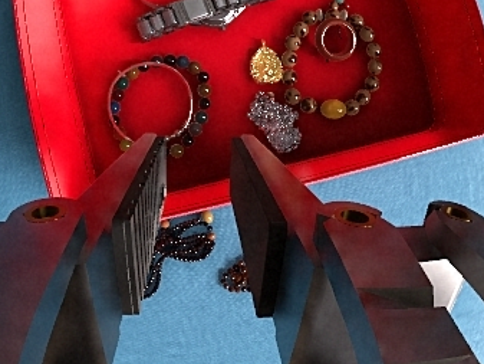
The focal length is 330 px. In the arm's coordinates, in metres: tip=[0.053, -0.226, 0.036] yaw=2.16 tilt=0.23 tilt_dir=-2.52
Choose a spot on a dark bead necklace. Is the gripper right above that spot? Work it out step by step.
Dark bead necklace: at (163, 243)
Spot straight below the gripper: (198, 154)
Offset right in the image ≈ -0.021 m
Offset up in the image ≈ -0.057 m
Image right, in the arm's axes = (cos(yaw), sin(yaw)) = (cos(2.16), sin(2.16)) = (-0.556, 0.831)
Image up, in the arm's axes = (-sin(yaw), cos(yaw)) = (-0.831, -0.556)
Move = offset right × image right + offset up × image up = -0.021 × (-0.556, 0.831) + (-0.057) × (-0.831, -0.556) = (0.059, 0.014) m
New position = tip + move = (0.053, -0.226) + (0.059, 0.014) = (0.112, -0.212) m
Distance to move = √(0.059² + 0.014²) = 0.061 m
Lined up (within 0.02 m)? 0.061 ≥ 0.02, so no
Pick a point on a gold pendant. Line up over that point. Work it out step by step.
Gold pendant: at (262, 66)
Spot straight below the gripper: (198, 154)
Offset right in the image ≈ 0.039 m
Offset up in the image ≈ 0.055 m
Image right, in the arm's axes = (cos(yaw), sin(yaw)) = (cos(2.16), sin(2.16)) = (-0.556, 0.831)
Image up, in the arm's axes = (-sin(yaw), cos(yaw)) = (-0.831, -0.556)
Move = offset right × image right + offset up × image up = 0.039 × (-0.556, 0.831) + 0.055 × (-0.831, -0.556) = (-0.067, 0.002) m
New position = tip + move = (0.053, -0.226) + (-0.067, 0.002) = (-0.014, -0.224) m
Distance to move = √((-0.067)² + 0.002²) = 0.067 m
Lined up before moving (within 0.02 m)? 0.067 ≥ 0.02, so no
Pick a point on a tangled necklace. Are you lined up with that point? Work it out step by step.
Tangled necklace: at (276, 121)
Spot straight below the gripper: (198, 154)
Offset right in the image ≈ 0.048 m
Offset up in the image ≈ 0.021 m
Image right, in the arm's axes = (cos(yaw), sin(yaw)) = (cos(2.16), sin(2.16)) = (-0.556, 0.831)
Image up, in the arm's axes = (-sin(yaw), cos(yaw)) = (-0.831, -0.556)
Move = offset right × image right + offset up × image up = 0.048 × (-0.556, 0.831) + 0.021 × (-0.831, -0.556) = (-0.044, 0.028) m
New position = tip + move = (0.053, -0.226) + (-0.044, 0.028) = (0.009, -0.198) m
Distance to move = √((-0.044)² + 0.028²) = 0.052 m
Lined up (within 0.02 m)? 0.052 ≥ 0.02, so no
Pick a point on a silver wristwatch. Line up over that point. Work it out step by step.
Silver wristwatch: at (193, 10)
Spot straight below the gripper: (198, 154)
Offset right in the image ≈ -0.004 m
Offset up in the image ≈ 0.086 m
Image right, in the arm's axes = (cos(yaw), sin(yaw)) = (cos(2.16), sin(2.16)) = (-0.556, 0.831)
Image up, in the arm's axes = (-sin(yaw), cos(yaw)) = (-0.831, -0.556)
Move = offset right × image right + offset up × image up = -0.004 × (-0.556, 0.831) + 0.086 × (-0.831, -0.556) = (-0.069, -0.051) m
New position = tip + move = (0.053, -0.226) + (-0.069, -0.051) = (-0.016, -0.277) m
Distance to move = √((-0.069)² + (-0.051)²) = 0.086 m
Lined up before moving (within 0.02 m)? 0.086 ≥ 0.02, so no
